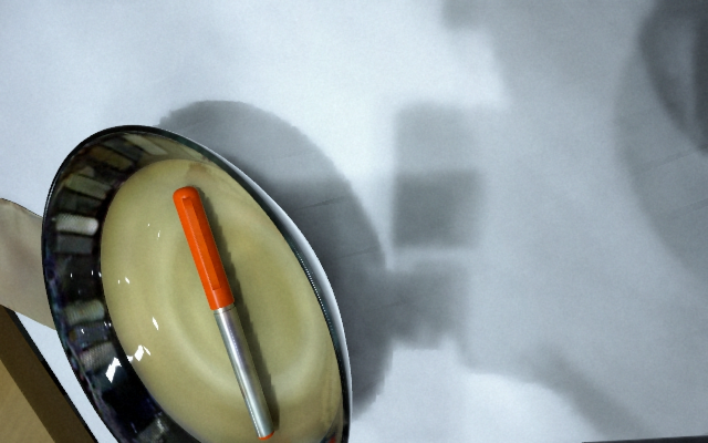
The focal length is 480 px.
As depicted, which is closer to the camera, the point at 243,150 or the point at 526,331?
the point at 526,331

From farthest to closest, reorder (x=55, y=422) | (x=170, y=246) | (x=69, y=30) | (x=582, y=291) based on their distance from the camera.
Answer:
(x=55, y=422), (x=69, y=30), (x=170, y=246), (x=582, y=291)

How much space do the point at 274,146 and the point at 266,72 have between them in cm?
3.6

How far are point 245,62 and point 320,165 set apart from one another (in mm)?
64

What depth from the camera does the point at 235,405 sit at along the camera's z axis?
28.2 cm

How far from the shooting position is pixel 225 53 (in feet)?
0.80

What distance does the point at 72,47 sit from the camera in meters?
0.30

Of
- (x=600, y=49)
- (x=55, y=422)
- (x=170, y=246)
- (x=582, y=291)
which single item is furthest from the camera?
(x=55, y=422)

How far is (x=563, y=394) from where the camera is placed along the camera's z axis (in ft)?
0.66

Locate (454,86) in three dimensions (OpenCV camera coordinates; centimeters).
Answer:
(4.0, -5.3, 19.0)

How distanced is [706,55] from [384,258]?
141 mm

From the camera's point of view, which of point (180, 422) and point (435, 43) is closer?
point (435, 43)

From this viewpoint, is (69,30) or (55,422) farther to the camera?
(55,422)

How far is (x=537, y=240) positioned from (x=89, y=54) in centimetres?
28.1

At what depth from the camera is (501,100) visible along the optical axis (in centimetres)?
18.2

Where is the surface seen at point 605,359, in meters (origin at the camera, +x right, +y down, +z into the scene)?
(0.099, 0.054, 0.188)

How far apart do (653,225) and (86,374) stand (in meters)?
0.30

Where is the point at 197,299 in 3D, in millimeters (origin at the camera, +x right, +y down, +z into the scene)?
(-91, 45, 278)

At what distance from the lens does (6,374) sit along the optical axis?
48.9 cm

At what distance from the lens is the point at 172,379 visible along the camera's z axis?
29.4cm

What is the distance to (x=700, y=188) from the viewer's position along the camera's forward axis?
0.16 m

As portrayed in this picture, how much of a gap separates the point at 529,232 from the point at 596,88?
5.8cm

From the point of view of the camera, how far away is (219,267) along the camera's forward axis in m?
0.25
